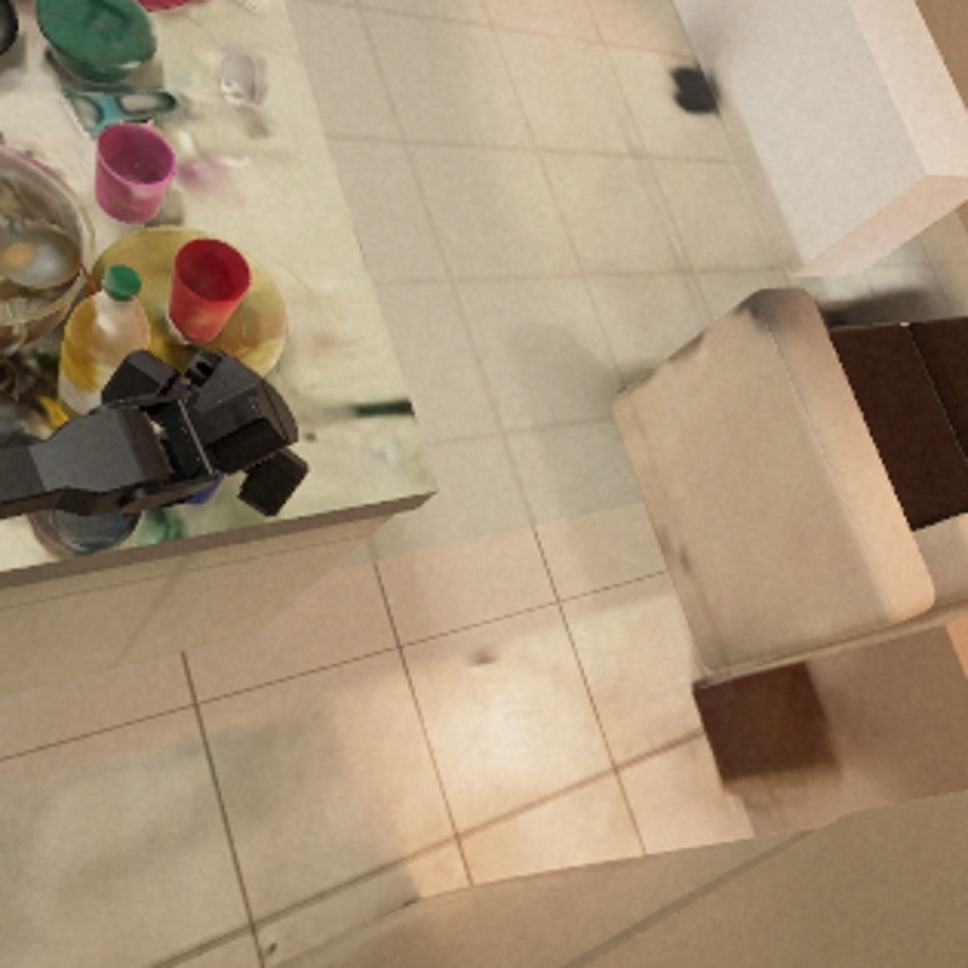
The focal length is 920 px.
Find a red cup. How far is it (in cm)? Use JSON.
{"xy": [210, 275], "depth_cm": 111.0}
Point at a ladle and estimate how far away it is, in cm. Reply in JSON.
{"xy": [38, 241], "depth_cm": 100.0}
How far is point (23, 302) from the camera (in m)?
0.969
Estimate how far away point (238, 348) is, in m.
1.166
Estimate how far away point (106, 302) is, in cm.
87.1
